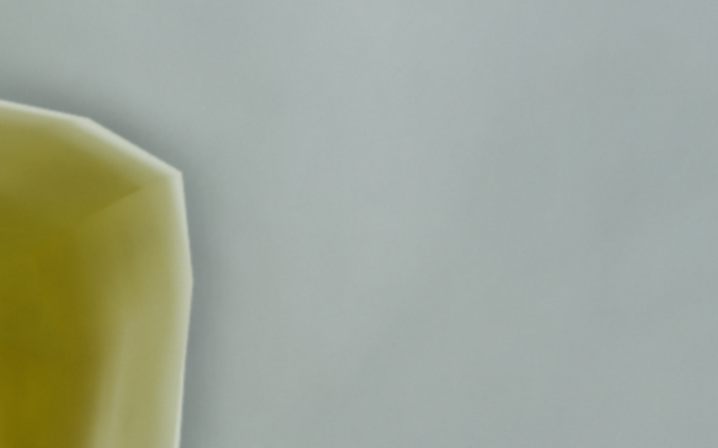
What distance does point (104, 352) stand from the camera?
0.370 feet

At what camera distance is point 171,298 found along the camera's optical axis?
0.135 meters

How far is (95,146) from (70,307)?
0.096 feet

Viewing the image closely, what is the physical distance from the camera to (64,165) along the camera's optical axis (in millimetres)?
123

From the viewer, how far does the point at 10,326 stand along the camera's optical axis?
0.102 meters

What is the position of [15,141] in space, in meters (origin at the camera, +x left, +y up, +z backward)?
(0.038, 0.009, -0.123)

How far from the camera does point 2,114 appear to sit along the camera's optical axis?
0.432 feet

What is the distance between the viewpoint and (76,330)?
0.355 feet

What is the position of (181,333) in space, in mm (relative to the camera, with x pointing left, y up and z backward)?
(22, -14, -141)

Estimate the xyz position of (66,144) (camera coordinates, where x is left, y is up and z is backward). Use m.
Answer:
(0.033, 0.009, -0.127)

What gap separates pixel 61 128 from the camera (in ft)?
0.430

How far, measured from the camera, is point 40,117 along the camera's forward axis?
13.3cm

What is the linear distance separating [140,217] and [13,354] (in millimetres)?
28

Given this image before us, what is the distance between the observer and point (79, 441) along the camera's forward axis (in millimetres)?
111
